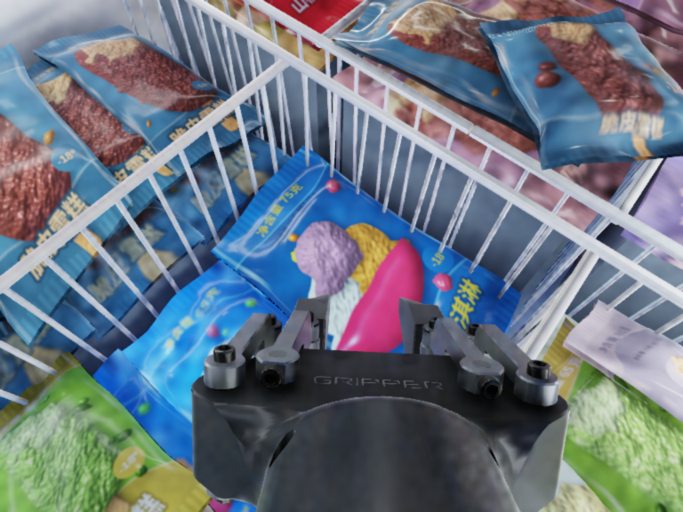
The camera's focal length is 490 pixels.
Give me the depth of point x=590, y=292. Report lengths in mm.
294 millimeters
I'd like to know which is nearer the camera: point x=31, y=489 or point x=8, y=172.
Point x=31, y=489
If I'm looking through this camera, how far away is point x=38, y=476? Report lengths in mm.
227 millimeters
How far is point x=446, y=296 from where the picture was taken? Report lengths in mm.
283 millimeters
Is the gap between the camera and point x=178, y=90 smaller than 150 millimeters?
No
